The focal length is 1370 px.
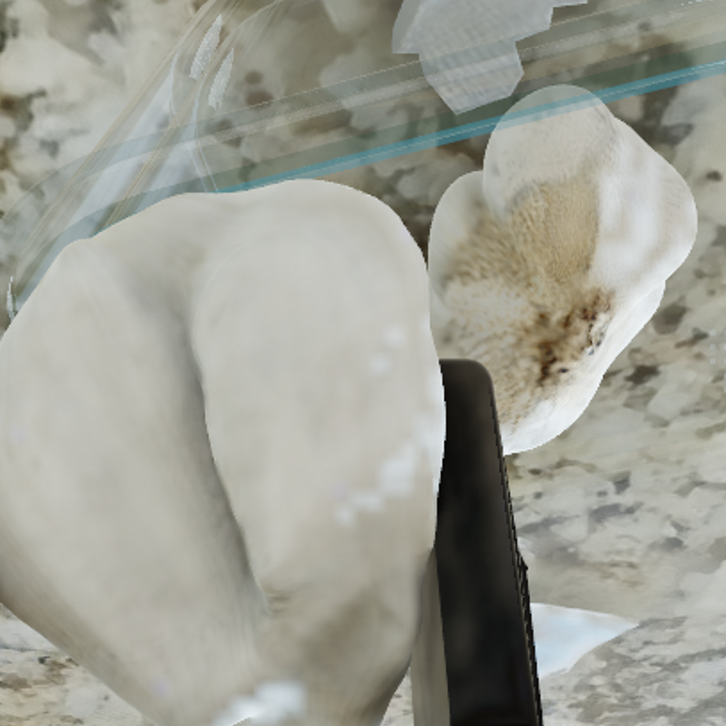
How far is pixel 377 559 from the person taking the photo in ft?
0.360

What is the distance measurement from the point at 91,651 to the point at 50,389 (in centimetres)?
2.1

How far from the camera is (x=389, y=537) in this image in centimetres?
11.0

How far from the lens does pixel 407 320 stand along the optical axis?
11.0 cm

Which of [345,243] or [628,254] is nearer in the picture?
[345,243]

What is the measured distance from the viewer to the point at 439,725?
0.349ft

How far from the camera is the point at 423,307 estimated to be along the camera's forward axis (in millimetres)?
111

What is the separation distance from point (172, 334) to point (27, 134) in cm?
10.2

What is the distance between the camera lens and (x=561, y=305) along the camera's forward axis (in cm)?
17.9

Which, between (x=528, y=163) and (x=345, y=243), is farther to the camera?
(x=528, y=163)

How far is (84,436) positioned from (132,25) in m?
0.099

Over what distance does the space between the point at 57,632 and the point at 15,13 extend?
108 mm

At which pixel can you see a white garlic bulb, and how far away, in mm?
[115,484], 108 mm

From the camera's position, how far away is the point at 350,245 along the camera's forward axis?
112 millimetres

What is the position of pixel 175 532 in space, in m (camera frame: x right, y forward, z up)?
(-0.015, 0.109, -0.013)

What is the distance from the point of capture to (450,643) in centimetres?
10.5

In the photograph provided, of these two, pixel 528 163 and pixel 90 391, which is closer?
pixel 90 391

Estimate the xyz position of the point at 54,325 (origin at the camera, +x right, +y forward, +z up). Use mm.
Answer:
(-25, 112, 3)
